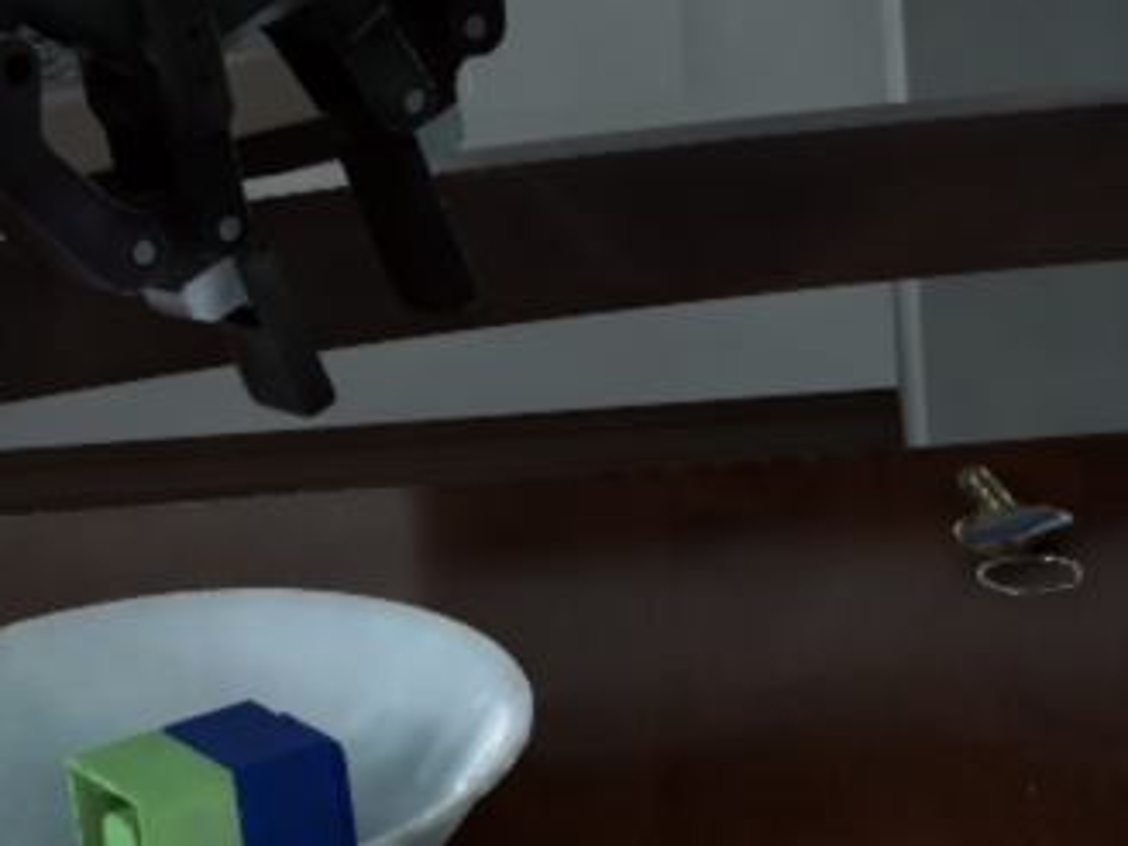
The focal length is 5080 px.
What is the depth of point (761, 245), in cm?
121.4
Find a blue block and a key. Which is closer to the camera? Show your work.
Blue block: pixel (318, 823), depth ≈ 93.4 cm
Key: pixel (988, 534), depth ≈ 109.7 cm
Compare the depths: 93.4 < 109.7
Closer: blue block
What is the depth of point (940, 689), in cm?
103.2
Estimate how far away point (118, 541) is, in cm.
113.4
